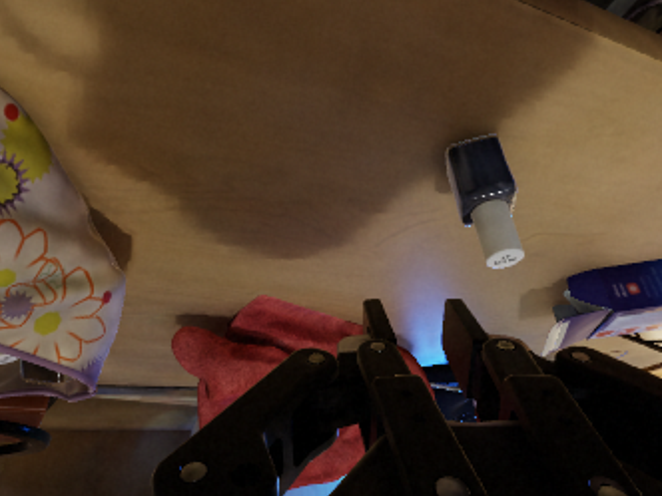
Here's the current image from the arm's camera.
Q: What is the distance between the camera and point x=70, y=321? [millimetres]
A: 210
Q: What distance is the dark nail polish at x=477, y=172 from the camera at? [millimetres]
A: 209
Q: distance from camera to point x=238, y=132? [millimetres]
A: 205
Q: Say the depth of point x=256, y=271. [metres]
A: 0.316
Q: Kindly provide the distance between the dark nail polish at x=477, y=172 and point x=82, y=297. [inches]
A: 8.0
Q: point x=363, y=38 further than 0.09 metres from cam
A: yes
